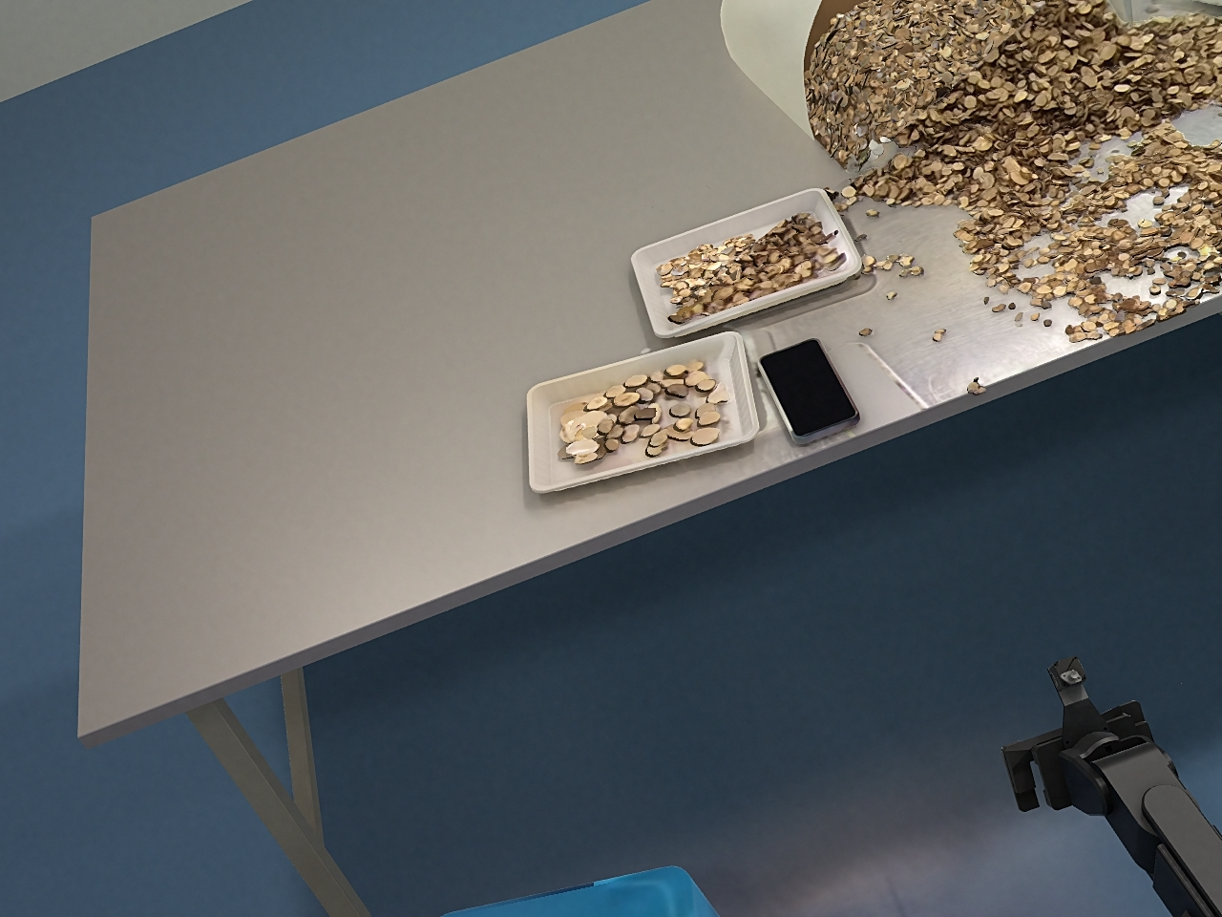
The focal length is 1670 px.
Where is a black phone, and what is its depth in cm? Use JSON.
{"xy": [811, 397], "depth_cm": 191.4}
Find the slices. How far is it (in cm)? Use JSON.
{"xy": [794, 245], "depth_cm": 214.1}
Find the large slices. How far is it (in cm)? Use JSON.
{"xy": [589, 440], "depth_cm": 196.4}
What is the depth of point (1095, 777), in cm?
150.9
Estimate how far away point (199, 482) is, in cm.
215.2
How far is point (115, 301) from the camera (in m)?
2.56
